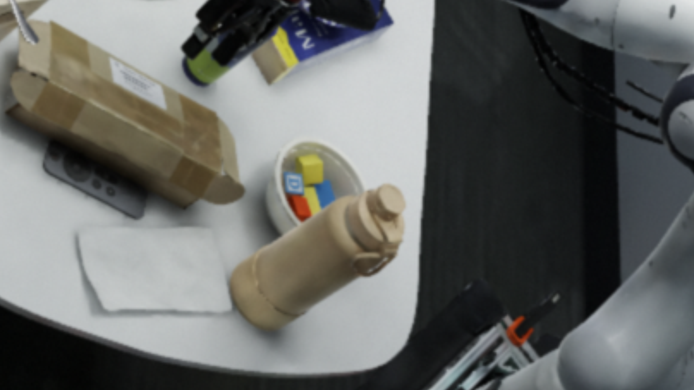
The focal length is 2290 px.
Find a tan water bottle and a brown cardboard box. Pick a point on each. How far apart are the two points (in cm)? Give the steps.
Tan water bottle: at (267, 298), depth ≈ 272.7 cm
Brown cardboard box: at (78, 85), depth ≈ 264.9 cm
Difference across the image ≈ 33.1 cm
Depth difference = 272.7 − 264.9 = 7.8 cm
Distance = √(difference across the image² + depth difference²) = √(33.1² + 7.8²) = 34.0 cm
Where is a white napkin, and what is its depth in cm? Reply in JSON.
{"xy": [148, 255], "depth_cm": 270.1}
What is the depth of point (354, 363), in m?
2.85
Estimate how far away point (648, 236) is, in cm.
443.5
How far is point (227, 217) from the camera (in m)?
2.82
